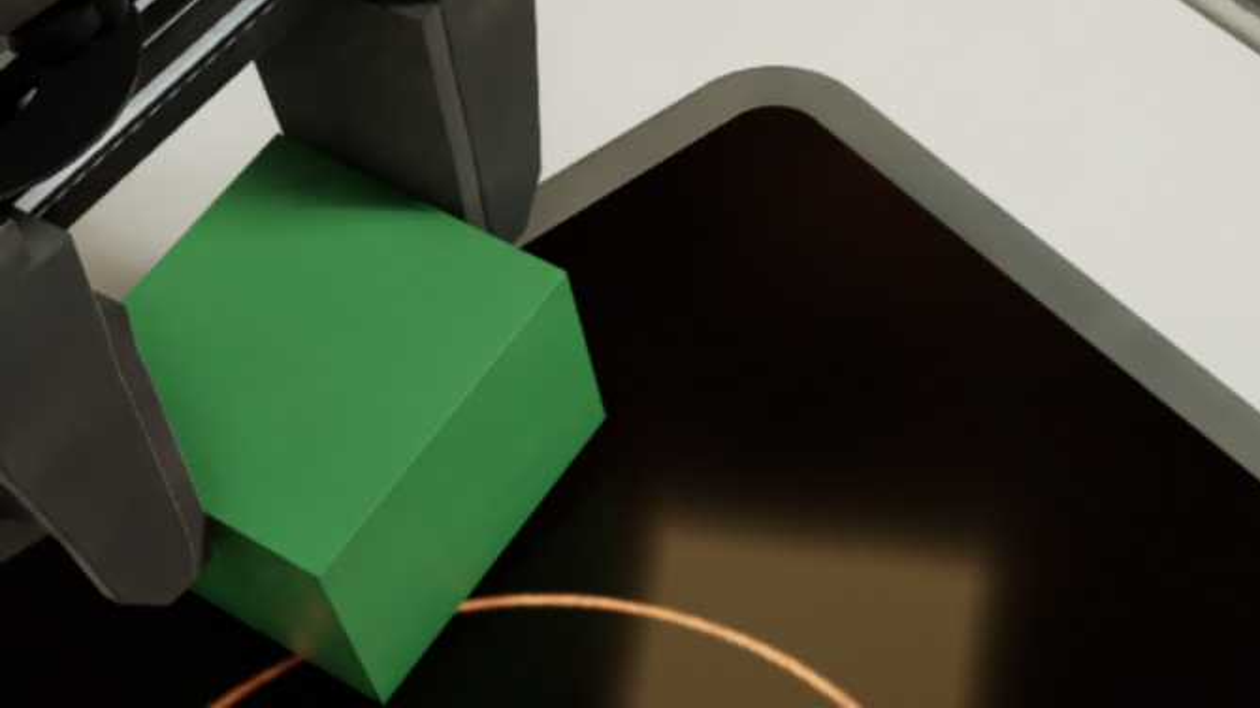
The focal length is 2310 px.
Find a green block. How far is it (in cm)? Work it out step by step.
Location: (343, 341)
Edge pixels: (158, 261), (514, 536)
Span in pixels = √((514 − 158)² + (536 − 261)²) = 450 px
Real span ≈ 4.4 cm
Distance from the camera = focal length × real span ÷ span in pixels = 2310 × 4.4 ÷ 450 = 22.6 cm
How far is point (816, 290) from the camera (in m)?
0.26
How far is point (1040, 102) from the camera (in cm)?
28.0
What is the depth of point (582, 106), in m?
0.28
